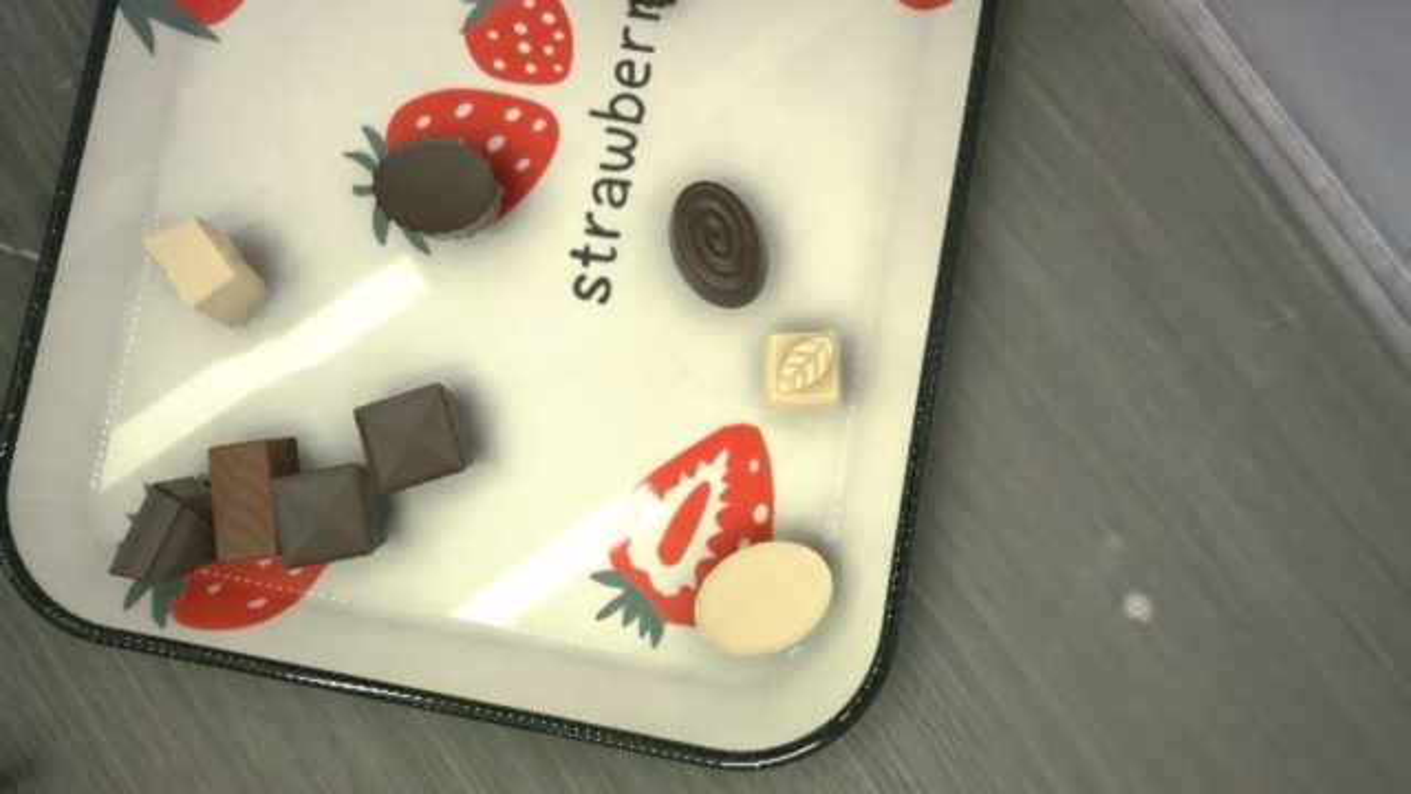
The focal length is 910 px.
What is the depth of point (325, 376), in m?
0.276
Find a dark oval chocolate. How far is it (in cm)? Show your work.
Pixel: (439, 186)
Opposite edges: (373, 187), (497, 187)
Span in the image = 497 - 373 = 124 px
Actual span: about 3.6 cm
Depth = focal length * actual span / span in the image = 910 * 3.6 / 124 = 26.4 cm
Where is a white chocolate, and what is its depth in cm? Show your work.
Pixel: (199, 265)
Opposite edges: (178, 290), (231, 245)
Span in the image = sqrt((231 - 178)^2 + (290 - 245)^2) = 70 px
Actual span: about 2.0 cm
Depth = focal length * actual span / span in the image = 910 * 2.0 / 70 = 26.0 cm
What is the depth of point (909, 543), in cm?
24.7
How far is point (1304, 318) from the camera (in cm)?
26.5
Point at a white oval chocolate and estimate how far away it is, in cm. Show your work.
Pixel: (761, 607)
Opposite edges: (714, 647), (812, 549)
Span in the image = sqrt((812 - 714)^2 + (647 - 549)^2) = 139 px
Actual span: about 3.8 cm
Depth = focal length * actual span / span in the image = 910 * 3.8 / 139 = 24.9 cm
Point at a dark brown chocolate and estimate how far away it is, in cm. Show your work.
Pixel: (155, 532)
Opposite edges: (155, 483), (164, 580)
Span in the image = sqrt((164 - 155)^2 + (580 - 483)^2) = 97 px
Actual span: about 2.7 cm
Depth = focal length * actual span / span in the image = 910 * 2.7 / 97 = 25.3 cm
